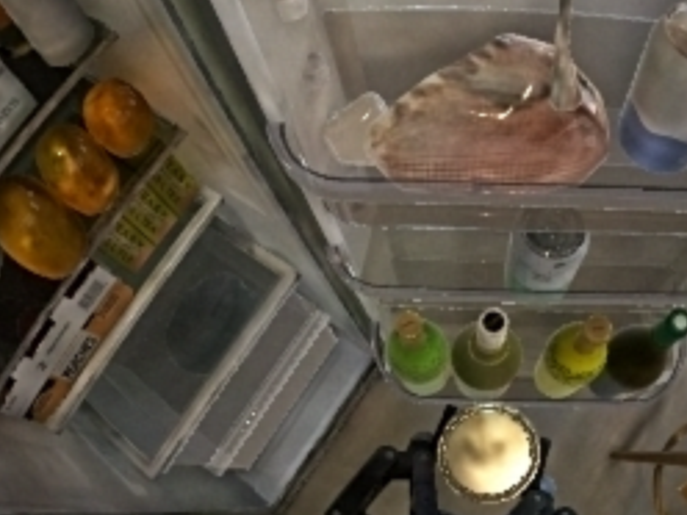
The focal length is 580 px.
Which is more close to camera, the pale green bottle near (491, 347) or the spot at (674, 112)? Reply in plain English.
The spot at (674, 112), it seems.

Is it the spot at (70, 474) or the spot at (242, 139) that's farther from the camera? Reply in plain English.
It would be the spot at (70, 474).

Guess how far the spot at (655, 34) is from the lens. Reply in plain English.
Estimated at 11.4in.

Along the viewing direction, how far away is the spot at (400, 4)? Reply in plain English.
It's roughly 13.8in from the lens.

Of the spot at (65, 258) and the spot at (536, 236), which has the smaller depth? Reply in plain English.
The spot at (536, 236), I think.

